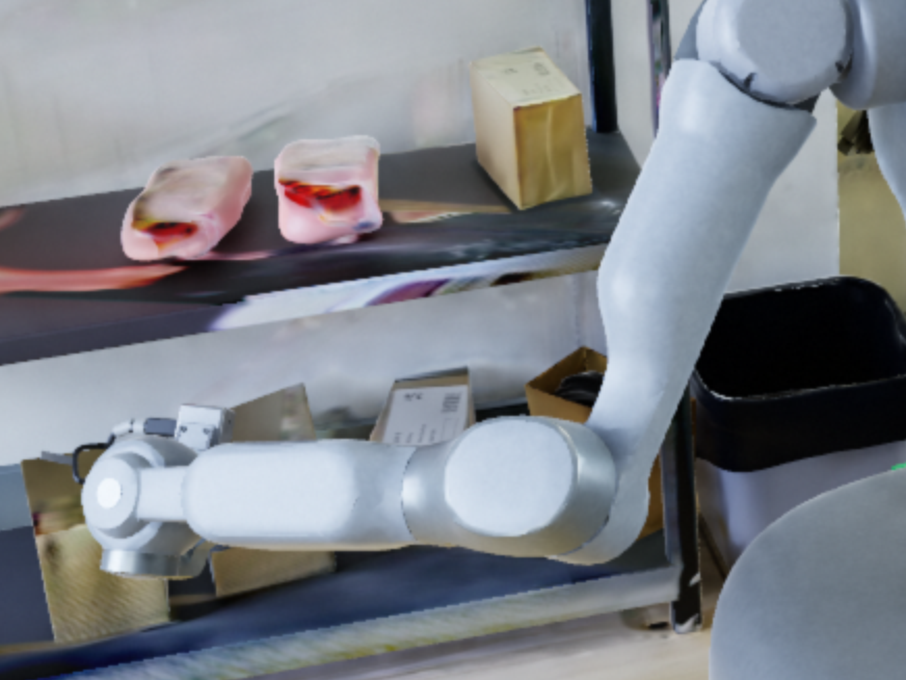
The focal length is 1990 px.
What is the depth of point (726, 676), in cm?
160.5
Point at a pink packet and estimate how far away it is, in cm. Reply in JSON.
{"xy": [329, 196], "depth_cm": 181.6}
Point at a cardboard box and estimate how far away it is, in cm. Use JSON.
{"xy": [541, 152], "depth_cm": 188.3}
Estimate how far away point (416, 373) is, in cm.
216.0
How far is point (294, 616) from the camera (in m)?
1.92
